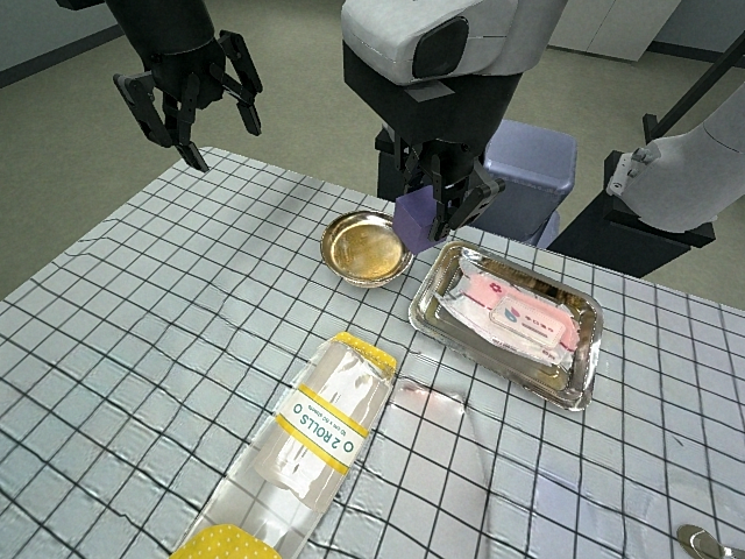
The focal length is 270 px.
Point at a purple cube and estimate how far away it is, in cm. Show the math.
Pixel: (413, 213)
Edge pixels: (407, 194), (428, 248)
Span in pixels = √((428 − 407)² + (248 − 194)²) = 58 px
Real span ≈ 6.9 cm
Distance from the camera = focal length × real span ÷ span in pixels = 270 × 6.9 ÷ 58 = 32.1 cm
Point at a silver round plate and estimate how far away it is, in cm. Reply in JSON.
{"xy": [375, 241], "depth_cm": 41.8}
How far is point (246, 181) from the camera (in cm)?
56.4
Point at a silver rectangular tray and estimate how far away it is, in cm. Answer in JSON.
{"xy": [566, 397], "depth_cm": 35.0}
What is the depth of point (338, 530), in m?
0.290
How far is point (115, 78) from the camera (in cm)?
23.8
